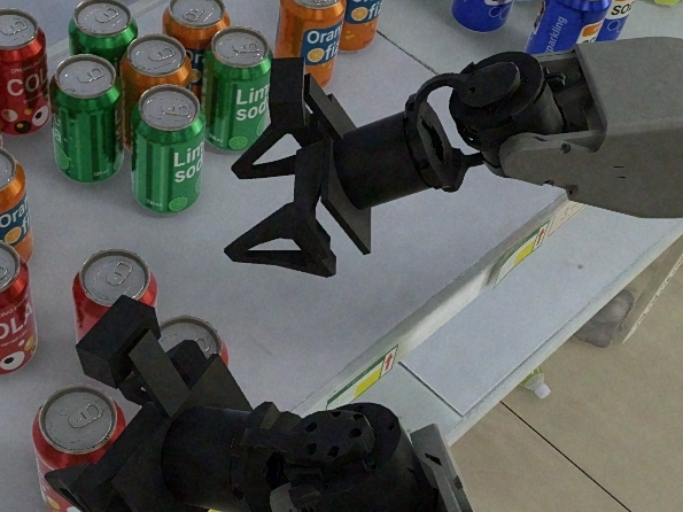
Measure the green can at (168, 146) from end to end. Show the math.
Actual size ≈ 12.0 cm
Opposite edges: (168, 84), (168, 213)
Size in pixels = 213 - 84 = 129 px
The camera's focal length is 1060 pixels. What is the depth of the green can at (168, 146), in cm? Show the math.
Depth = focal length * actual size / size in pixels = 1060 * 12.0 / 129 = 98.6 cm
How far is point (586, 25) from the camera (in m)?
1.087
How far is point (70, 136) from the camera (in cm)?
96.2
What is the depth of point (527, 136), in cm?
67.4
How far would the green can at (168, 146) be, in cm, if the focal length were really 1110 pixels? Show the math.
Depth = focal length * actual size / size in pixels = 1110 * 12.0 / 129 = 103.3 cm
